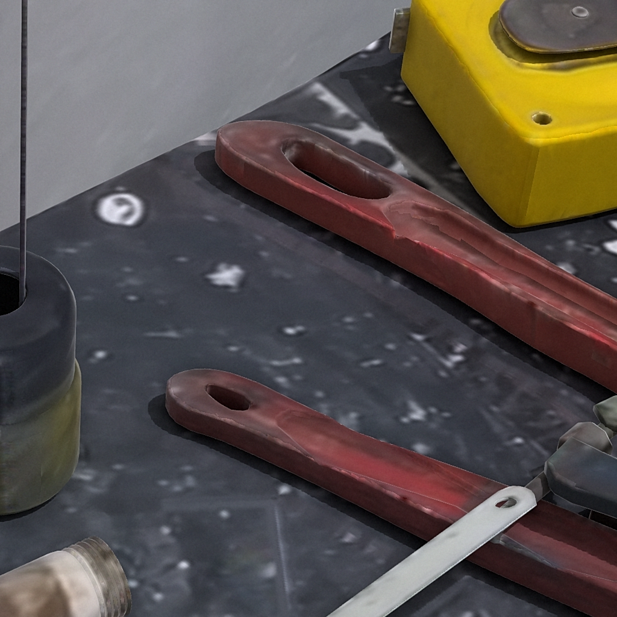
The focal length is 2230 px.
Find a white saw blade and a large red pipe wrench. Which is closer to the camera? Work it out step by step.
White saw blade: pixel (480, 520), depth ≈ 52.7 cm
Large red pipe wrench: pixel (489, 267), depth ≈ 61.7 cm
Comparison: 52.7 < 61.7
Closer: white saw blade
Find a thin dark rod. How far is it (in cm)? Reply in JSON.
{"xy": [23, 212], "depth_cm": 50.6}
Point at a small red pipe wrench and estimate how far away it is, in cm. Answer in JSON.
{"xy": [360, 469], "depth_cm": 55.6}
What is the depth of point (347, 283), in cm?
62.1
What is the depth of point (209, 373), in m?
0.576
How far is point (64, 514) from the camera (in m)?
0.549
